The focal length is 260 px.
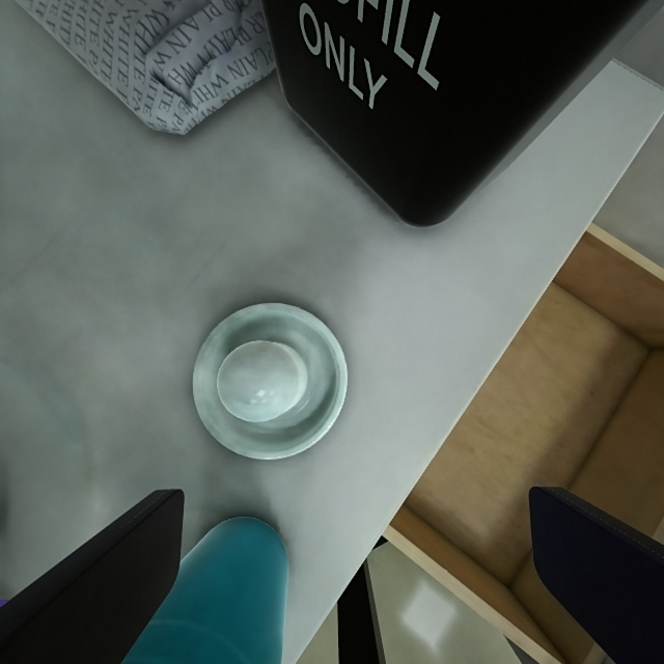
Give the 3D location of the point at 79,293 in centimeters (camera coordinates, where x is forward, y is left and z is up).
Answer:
(19.4, 19.0, 2.9)

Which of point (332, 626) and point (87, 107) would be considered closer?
point (87, 107)

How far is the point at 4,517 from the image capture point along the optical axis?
174mm

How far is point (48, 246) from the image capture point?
0.20 m

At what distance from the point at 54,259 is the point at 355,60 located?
0.25 metres

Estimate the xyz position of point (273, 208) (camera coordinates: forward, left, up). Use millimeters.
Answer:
(203, 46, 98)

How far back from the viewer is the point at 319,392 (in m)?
0.18

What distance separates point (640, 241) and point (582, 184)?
0.23m

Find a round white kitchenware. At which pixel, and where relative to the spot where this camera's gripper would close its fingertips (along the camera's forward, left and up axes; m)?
(241,396), offset (0.045, 0.049, 0.020)

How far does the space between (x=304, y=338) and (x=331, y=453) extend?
0.270 ft

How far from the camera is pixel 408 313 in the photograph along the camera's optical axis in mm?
193

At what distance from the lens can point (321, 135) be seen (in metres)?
0.19

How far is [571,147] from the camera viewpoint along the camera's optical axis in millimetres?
210

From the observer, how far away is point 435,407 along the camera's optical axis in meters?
0.18

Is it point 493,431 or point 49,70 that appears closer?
point 49,70

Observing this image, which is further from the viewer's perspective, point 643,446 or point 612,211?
point 612,211

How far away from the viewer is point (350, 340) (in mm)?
190
